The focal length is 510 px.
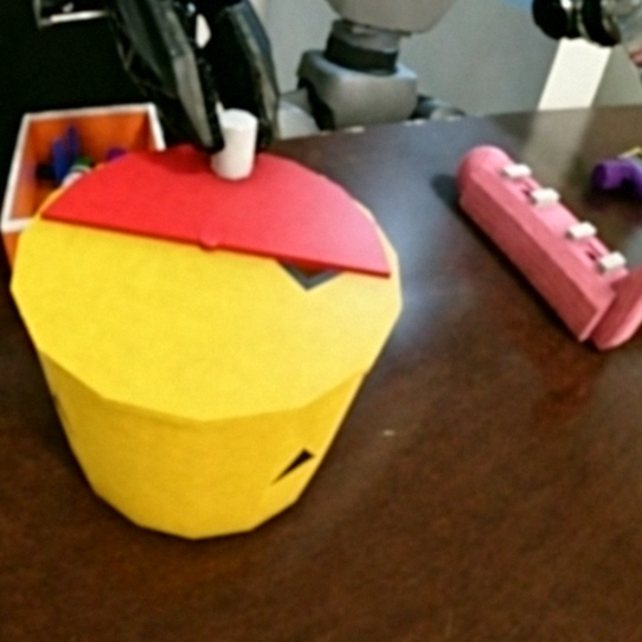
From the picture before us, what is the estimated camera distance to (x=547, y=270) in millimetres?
311

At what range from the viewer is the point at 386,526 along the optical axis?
20.5cm

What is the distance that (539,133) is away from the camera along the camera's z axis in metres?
0.526

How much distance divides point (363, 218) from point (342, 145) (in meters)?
0.269

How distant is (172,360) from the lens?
118mm

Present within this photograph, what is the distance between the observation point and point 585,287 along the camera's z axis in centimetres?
28.8

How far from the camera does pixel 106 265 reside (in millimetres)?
133

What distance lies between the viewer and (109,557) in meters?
0.170

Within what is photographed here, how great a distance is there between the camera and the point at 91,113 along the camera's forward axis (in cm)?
28.5

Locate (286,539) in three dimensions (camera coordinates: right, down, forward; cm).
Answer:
(-1.1, 8.8, 19.3)

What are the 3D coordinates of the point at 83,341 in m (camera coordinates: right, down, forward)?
(-0.057, 0.006, 0.115)

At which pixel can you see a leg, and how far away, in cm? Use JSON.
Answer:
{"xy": [556, 267], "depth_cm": 30.4}

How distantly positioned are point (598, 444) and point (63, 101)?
151.9 centimetres

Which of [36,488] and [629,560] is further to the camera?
[629,560]

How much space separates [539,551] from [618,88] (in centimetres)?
89.3

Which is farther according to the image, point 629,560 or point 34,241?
point 629,560

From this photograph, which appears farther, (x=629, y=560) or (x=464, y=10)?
(x=464, y=10)

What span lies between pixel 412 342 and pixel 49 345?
20.2cm
